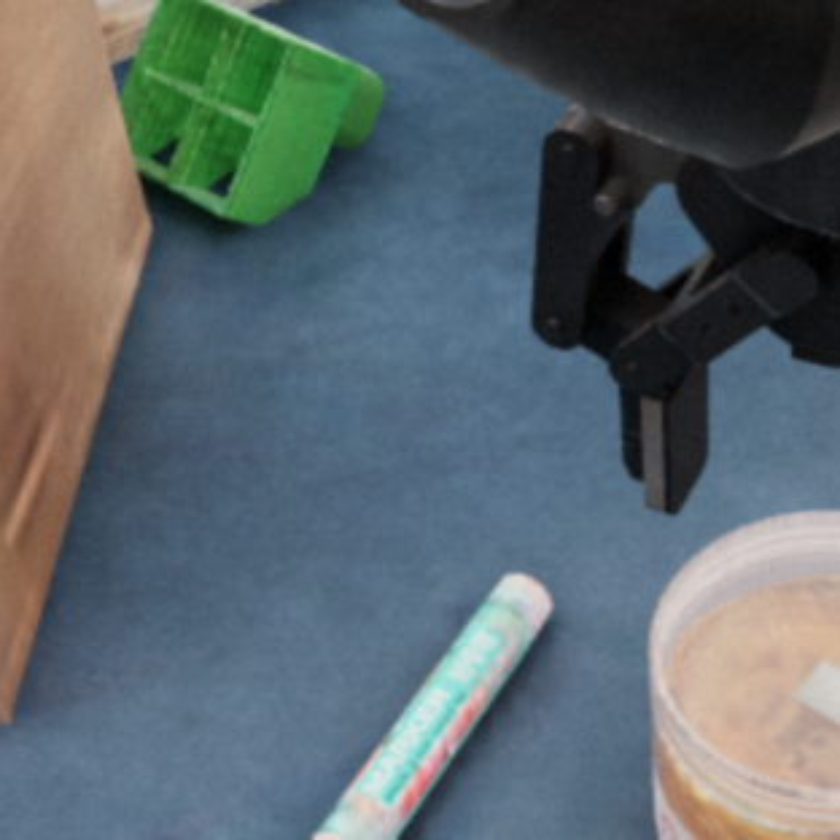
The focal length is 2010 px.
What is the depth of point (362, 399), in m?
0.608
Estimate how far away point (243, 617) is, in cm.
54.5
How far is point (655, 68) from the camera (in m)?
0.171
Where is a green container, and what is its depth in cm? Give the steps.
Pixel: (240, 60)
Edge pixels: (132, 67), (325, 157)
Size in pixels = sqrt((325 - 132)^2 + (157 - 67)^2) = 213 px
Physical size: about 7.2 cm
Distance = focal length * physical size / size in pixels = 2010 * 7.2 / 213 = 67.9 cm
